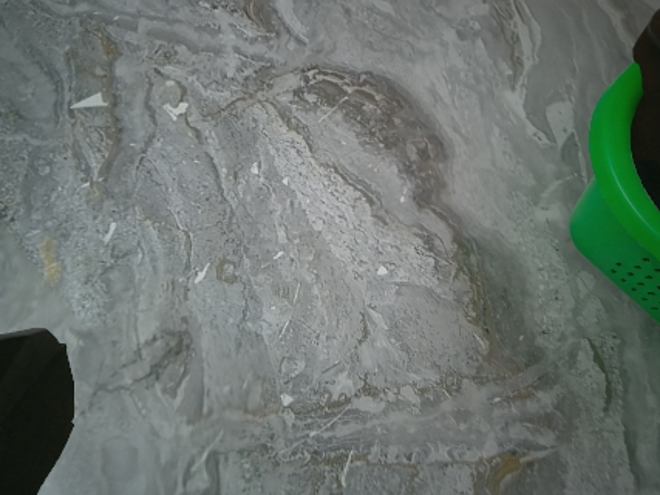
Query: Which object, the green basket at (642, 232) or the surface at (116, 192), has more distance to the camera?
Result: Looks like the surface at (116, 192).
Query: How far into the scene is the surface at (311, 42), counting from the camera (cm)?
Result: Close to 31.8 centimetres.
Query: i need the depth for the surface at (628, 412)
Give it in cm.
Result: Close to 26.2 centimetres.
Query: Which one is closer to the lens, the surface at (637, 314) or the surface at (595, 76), in this image?
Result: The closer one is the surface at (637, 314).
